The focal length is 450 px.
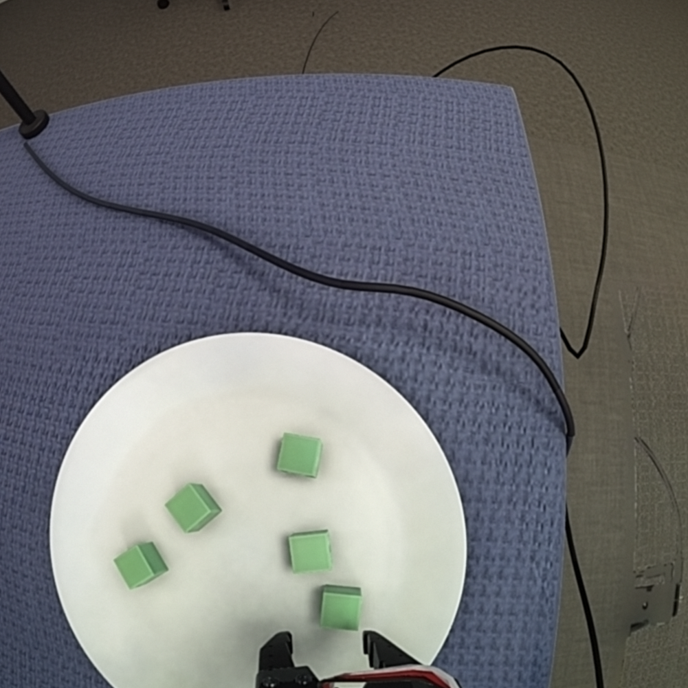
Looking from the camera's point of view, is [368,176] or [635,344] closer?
[368,176]

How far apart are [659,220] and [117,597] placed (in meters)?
1.54

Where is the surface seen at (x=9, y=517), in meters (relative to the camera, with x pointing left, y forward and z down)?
(0.237, 0.241, 0.116)

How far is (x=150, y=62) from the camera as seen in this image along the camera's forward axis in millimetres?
1446

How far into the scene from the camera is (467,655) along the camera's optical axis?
0.686ft

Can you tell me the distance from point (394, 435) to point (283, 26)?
180.0cm

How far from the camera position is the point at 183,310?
28.3cm

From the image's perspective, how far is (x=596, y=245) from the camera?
1108 millimetres

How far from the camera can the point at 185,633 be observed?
0.709 ft

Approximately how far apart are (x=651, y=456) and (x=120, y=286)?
116.2cm

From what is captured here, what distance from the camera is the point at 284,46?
141.5cm

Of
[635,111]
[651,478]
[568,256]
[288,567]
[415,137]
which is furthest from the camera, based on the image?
[635,111]

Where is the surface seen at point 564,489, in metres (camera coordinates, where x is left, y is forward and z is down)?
(-0.133, 0.239, 0.085)

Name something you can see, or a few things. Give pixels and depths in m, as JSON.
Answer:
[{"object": "green cube", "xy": [344, 607], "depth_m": 0.203}]

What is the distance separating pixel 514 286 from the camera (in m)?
0.28

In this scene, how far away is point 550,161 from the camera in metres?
1.20

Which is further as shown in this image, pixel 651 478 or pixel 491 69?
pixel 491 69

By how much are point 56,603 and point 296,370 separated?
0.750ft
